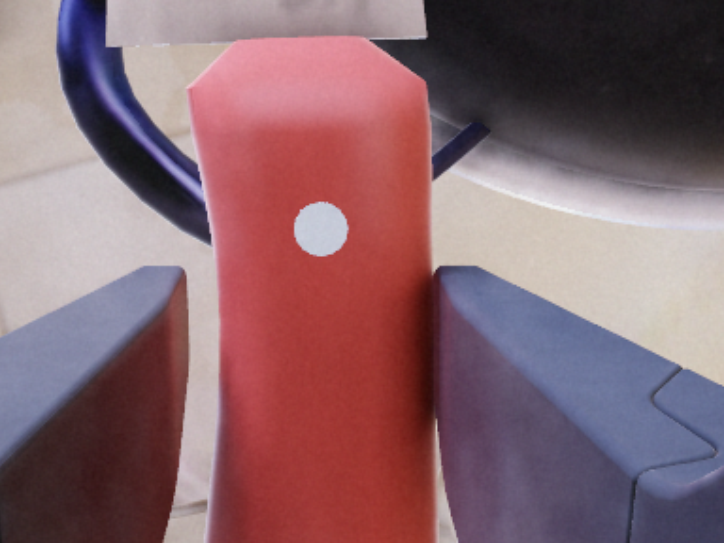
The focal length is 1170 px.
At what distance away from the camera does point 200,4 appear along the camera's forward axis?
109 millimetres

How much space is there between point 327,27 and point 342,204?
0.02 metres

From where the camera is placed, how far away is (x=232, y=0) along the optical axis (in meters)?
0.11

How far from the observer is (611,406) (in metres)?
0.07

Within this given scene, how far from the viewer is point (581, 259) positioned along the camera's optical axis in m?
0.73

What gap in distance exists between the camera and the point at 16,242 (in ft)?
2.24

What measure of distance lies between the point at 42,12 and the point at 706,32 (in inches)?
19.91

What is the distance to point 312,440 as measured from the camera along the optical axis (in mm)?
106

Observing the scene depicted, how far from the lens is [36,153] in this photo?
2.227 ft

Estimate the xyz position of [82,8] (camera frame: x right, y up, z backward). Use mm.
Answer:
(-70, 66, -287)

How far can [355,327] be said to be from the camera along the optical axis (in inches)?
4.13

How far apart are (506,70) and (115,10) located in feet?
0.56

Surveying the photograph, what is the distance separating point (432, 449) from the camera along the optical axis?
0.11 meters

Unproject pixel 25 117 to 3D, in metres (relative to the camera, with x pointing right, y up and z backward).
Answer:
(-0.198, 0.090, -0.676)

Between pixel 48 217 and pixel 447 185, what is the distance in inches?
9.47

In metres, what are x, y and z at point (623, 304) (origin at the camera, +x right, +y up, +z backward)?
(0.161, -0.020, -0.736)

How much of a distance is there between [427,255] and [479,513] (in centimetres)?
2.5

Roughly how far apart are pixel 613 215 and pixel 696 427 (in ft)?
0.84
